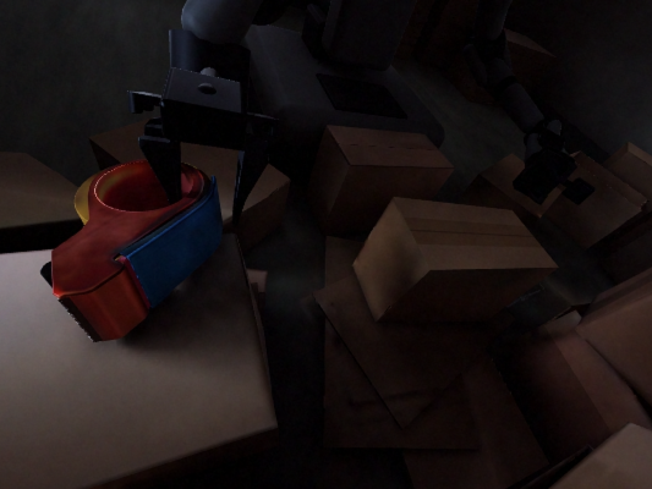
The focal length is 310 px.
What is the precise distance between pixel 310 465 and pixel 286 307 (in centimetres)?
23.6

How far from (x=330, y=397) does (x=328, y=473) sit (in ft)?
0.305

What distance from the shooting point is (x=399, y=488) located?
430 mm

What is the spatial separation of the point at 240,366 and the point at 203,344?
0.034 m

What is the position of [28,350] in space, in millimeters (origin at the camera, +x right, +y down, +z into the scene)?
(-205, 73, 226)

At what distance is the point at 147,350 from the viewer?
237mm

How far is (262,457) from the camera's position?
0.413 m

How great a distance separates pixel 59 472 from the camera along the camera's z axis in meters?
0.189

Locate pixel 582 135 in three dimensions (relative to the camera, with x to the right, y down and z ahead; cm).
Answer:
(127.5, -54.1, 145.3)

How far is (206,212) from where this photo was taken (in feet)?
0.862

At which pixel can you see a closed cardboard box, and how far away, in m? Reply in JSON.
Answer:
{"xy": [401, 160], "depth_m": 0.600}

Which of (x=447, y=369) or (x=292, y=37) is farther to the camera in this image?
(x=292, y=37)

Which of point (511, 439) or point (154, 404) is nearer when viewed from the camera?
point (154, 404)

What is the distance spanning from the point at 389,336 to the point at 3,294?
474mm

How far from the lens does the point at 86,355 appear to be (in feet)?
0.753

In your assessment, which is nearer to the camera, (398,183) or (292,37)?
(398,183)

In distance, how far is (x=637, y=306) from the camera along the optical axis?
384 mm

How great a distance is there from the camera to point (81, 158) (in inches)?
25.10
